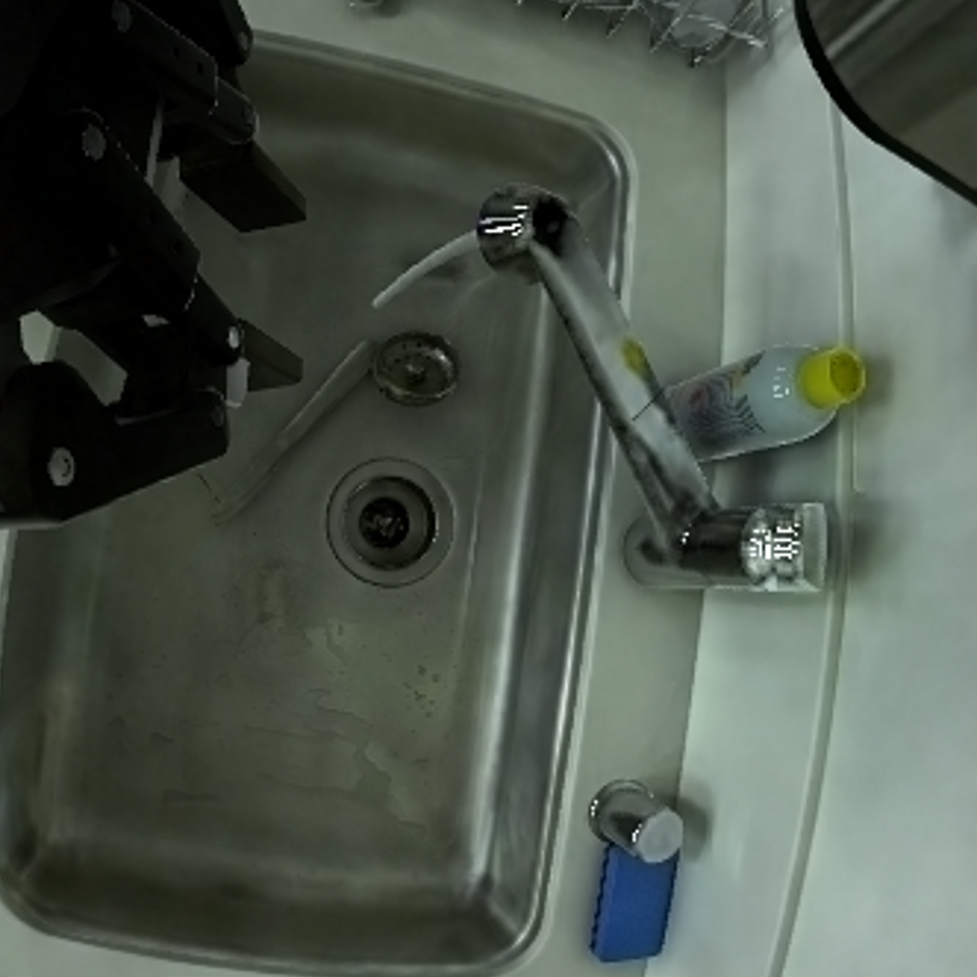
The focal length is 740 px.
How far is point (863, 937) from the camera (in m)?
0.319
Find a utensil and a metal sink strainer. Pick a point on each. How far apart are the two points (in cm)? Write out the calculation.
Utensil: pixel (245, 489), depth ~ 61.2 cm
Metal sink strainer: pixel (428, 378), depth ~ 66.4 cm
Gap in the image plane ~ 18.3 cm
Depth gap = 66.4 - 61.2 = 5.2 cm
Straight-line distance = sqrt(gap in the image plane**2 + depth gap**2) = sqrt(18.3**2 + 5.2**2) = 19.0 cm
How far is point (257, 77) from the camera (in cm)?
60.4
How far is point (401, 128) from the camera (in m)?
0.667
